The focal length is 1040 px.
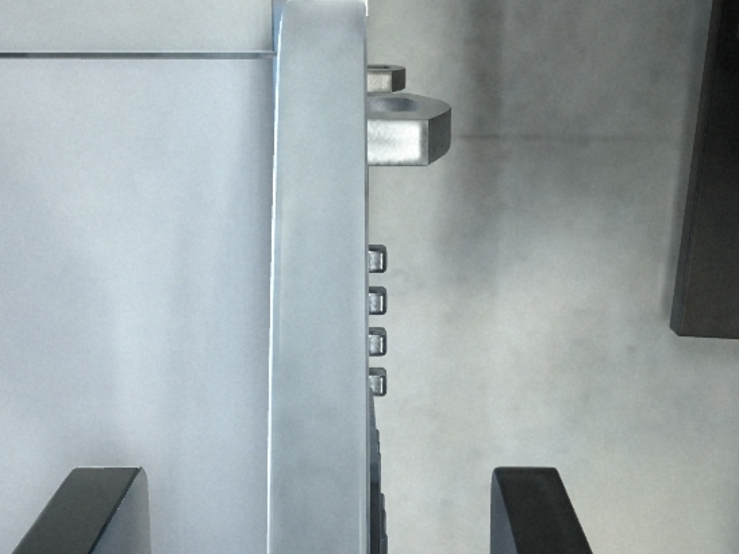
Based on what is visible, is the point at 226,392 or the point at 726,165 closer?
the point at 226,392

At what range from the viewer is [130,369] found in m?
0.128

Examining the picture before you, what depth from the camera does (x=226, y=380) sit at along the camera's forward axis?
0.129 meters

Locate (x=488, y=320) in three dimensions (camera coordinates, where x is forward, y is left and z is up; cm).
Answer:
(98.4, -11.3, -4.2)

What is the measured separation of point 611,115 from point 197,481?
86.1cm

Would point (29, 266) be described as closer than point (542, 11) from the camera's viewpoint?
Yes

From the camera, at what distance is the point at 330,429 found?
9.5 centimetres

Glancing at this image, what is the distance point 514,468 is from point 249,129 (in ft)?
0.163

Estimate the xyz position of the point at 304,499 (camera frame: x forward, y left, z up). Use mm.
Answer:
(93, 6, -20)

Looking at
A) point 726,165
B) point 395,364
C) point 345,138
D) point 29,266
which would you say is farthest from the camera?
point 395,364

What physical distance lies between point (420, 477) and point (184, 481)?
90.9 cm

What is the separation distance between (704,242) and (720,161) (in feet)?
0.239

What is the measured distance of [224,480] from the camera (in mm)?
132

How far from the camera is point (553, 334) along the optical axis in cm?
98.8

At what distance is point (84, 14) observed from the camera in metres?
0.116

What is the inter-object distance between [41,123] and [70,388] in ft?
0.107

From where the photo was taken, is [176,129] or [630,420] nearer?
[176,129]

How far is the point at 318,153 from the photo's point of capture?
4.04 inches

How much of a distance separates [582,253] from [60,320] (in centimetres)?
87.6

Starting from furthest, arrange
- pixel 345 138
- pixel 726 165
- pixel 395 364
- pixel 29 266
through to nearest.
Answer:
pixel 395 364 > pixel 726 165 > pixel 29 266 > pixel 345 138

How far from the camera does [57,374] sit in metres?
0.128

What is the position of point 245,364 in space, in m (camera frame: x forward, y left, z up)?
(0.128, 0.015, -0.011)

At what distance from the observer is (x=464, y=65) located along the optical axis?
3.046 ft
